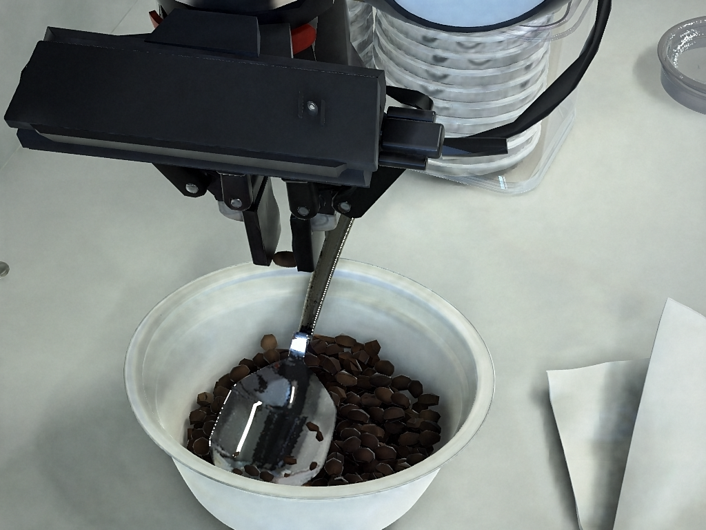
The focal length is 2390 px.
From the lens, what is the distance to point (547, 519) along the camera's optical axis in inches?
40.07

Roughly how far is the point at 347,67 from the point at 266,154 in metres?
0.044

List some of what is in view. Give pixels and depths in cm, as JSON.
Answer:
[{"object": "silver spoon", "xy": [285, 408], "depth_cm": 103.1}]

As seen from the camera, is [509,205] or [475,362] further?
[509,205]

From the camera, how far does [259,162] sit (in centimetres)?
82.6

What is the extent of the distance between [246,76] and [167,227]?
348mm

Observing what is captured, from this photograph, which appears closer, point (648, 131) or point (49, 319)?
point (49, 319)

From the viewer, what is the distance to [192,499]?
1020 millimetres

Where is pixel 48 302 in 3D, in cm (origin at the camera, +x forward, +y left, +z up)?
(112.3, 14.3, -1.8)

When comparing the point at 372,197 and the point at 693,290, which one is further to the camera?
the point at 693,290

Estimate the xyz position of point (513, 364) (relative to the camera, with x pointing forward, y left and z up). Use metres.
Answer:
(1.098, -0.074, -0.046)

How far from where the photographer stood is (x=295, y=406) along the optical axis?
1031mm

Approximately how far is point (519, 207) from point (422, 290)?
16.2 centimetres

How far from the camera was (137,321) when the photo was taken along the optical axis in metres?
1.113

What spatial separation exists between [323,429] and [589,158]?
0.279 meters

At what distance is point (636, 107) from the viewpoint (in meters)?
1.270

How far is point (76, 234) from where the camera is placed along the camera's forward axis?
45.87 inches

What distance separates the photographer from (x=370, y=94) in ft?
2.698
